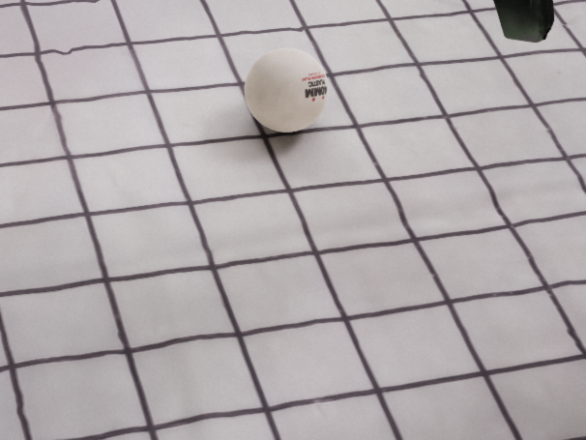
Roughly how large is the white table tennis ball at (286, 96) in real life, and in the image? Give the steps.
Actual size ≈ 4.0 cm
Endpoints: (286, 48), (286, 132)
Size in pixels = 132 − 48 = 84 px
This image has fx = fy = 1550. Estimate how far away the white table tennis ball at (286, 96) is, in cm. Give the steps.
Distance from the camera = focal length × actual size ÷ size in pixels = 1550 × 4.0 ÷ 84 = 73.8 cm
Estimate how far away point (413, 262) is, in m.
0.69
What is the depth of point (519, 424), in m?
0.62
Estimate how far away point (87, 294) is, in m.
0.65
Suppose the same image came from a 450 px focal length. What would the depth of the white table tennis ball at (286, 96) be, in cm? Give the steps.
Distance from the camera = focal length × actual size ÷ size in pixels = 450 × 4.0 ÷ 84 = 21.4 cm
